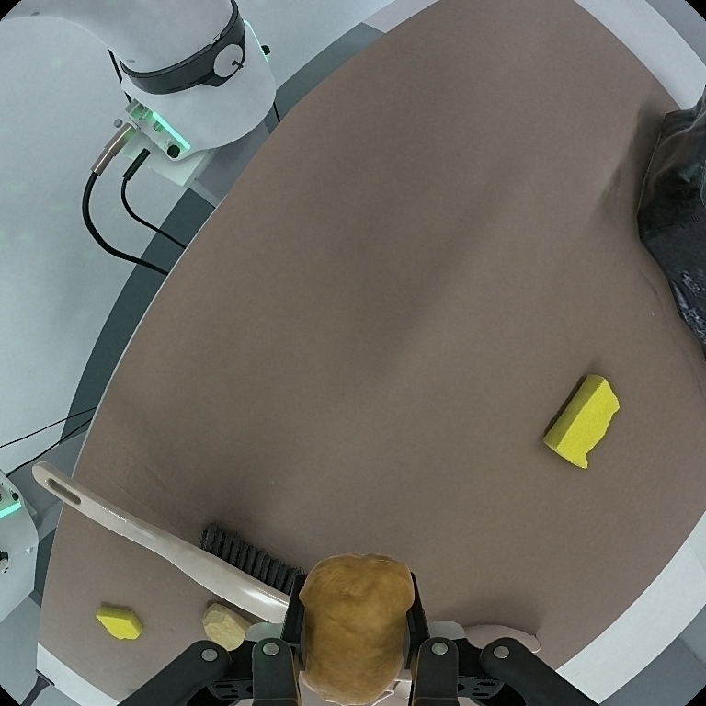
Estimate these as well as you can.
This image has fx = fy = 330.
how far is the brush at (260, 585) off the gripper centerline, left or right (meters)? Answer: Left: 0.074 meters.
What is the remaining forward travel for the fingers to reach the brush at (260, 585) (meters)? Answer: Around 0.091 meters.
